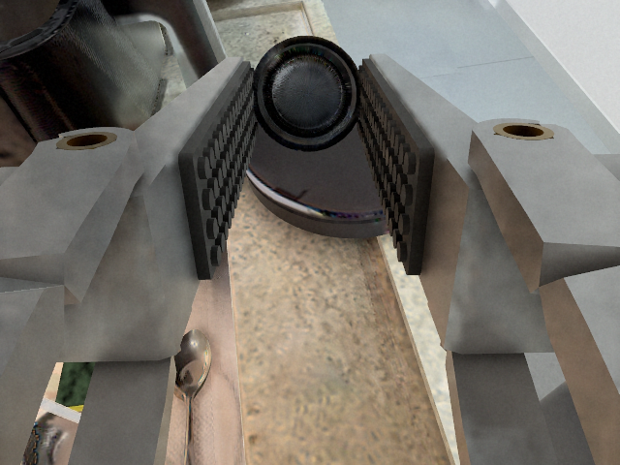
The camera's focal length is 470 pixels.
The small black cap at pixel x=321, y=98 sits 133 millimeters from the camera.
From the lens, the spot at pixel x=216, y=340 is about 465 millimeters away.
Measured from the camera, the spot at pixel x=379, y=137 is 89 millimeters away.
